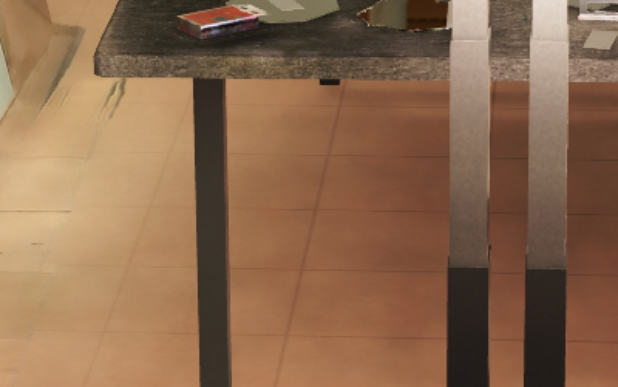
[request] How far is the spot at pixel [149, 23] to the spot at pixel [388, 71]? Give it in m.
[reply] 0.4
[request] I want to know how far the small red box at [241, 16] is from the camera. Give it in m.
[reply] 4.4
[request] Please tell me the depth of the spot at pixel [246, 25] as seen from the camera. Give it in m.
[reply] 4.4
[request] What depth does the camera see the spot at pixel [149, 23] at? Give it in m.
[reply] 4.4
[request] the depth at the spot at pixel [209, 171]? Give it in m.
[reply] 4.5
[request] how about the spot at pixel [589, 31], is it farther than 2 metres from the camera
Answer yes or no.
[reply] Yes
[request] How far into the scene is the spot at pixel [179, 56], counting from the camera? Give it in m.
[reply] 4.3
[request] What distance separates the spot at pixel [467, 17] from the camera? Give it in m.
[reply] 3.9
